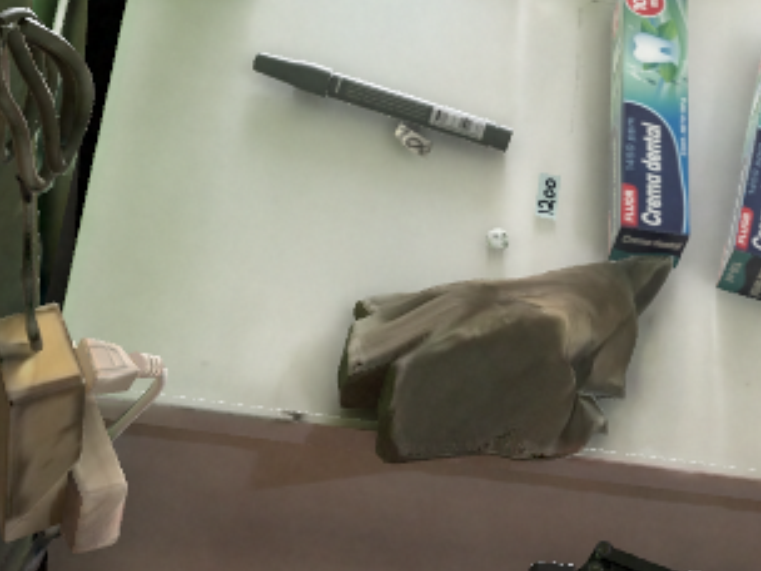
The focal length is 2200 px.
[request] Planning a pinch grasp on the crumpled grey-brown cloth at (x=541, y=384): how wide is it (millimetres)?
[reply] 96
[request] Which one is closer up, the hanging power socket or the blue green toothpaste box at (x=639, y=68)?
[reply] hanging power socket
